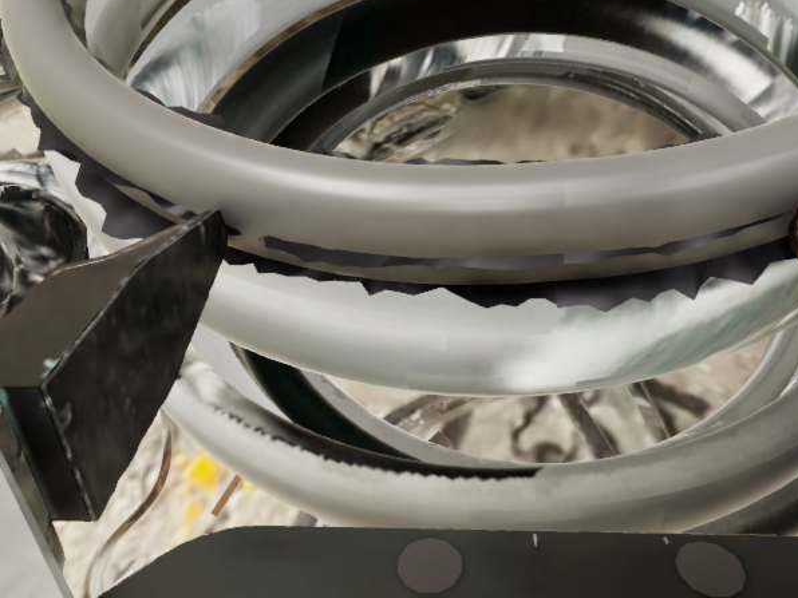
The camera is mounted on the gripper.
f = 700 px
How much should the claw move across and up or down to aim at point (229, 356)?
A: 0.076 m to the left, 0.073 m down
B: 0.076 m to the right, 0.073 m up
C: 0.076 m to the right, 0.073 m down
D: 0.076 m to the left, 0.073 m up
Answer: A
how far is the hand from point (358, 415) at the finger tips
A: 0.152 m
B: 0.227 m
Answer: A
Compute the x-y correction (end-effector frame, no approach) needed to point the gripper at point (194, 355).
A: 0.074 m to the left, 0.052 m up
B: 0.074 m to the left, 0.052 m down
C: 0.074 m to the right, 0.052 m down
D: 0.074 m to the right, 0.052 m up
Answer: B
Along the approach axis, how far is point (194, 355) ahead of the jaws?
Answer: 0.016 m
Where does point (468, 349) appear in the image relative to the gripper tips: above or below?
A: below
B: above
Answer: A
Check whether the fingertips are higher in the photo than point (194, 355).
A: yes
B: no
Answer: A
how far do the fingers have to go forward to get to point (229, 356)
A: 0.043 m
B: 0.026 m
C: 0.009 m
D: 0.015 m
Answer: A
